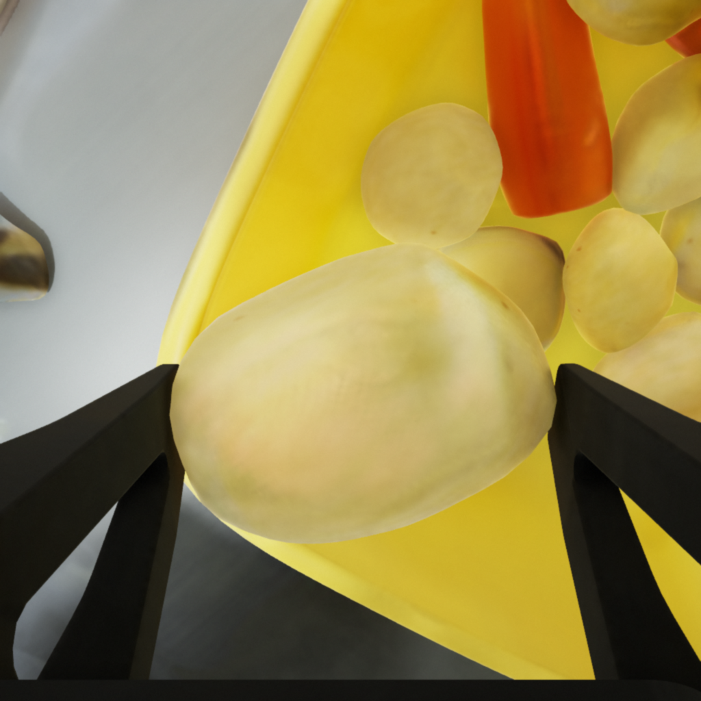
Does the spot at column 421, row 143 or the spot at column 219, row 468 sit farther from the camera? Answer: The spot at column 421, row 143
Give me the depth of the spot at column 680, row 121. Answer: 8.4 inches
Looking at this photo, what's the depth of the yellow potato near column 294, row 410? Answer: 4.0 inches
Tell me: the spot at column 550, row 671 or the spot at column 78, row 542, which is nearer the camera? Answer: The spot at column 78, row 542
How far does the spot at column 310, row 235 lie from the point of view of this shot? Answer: 9.5 inches
